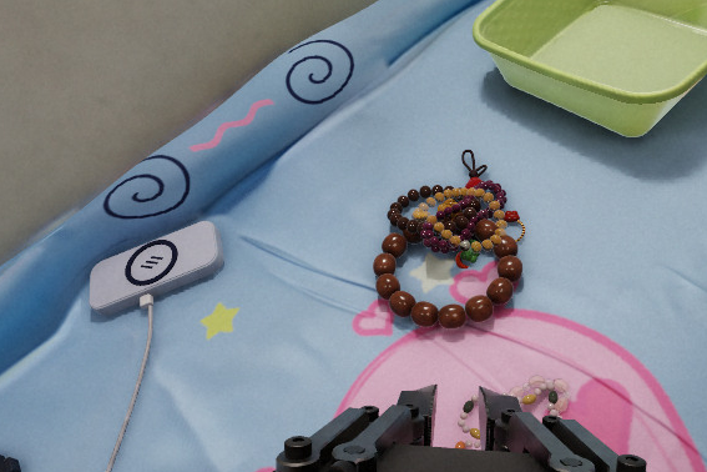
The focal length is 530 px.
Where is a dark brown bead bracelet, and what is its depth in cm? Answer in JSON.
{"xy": [412, 229], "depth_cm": 37.2}
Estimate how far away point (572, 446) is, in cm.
14.4
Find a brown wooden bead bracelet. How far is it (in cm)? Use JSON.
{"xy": [510, 267], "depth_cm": 34.4}
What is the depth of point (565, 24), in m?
0.490
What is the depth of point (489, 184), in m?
0.392
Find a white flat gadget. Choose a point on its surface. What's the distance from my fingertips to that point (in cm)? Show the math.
Where the fingertips would meet: at (457, 391), depth ≈ 23.9 cm
White flat gadget: at (192, 245), depth ≈ 41.5 cm
Forward = object depth - fingertip depth = 41.5 - 23.9 = 17.6 cm
Right of the fingertips ≈ -20.0 cm
Down from the fingertips ≈ -8.0 cm
Total distance = √(forward² + right² + down²) = √(17.6² + (-20.0)² + (-8.0)²) = 27.8 cm
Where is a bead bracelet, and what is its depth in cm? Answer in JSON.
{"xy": [485, 245], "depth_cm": 35.0}
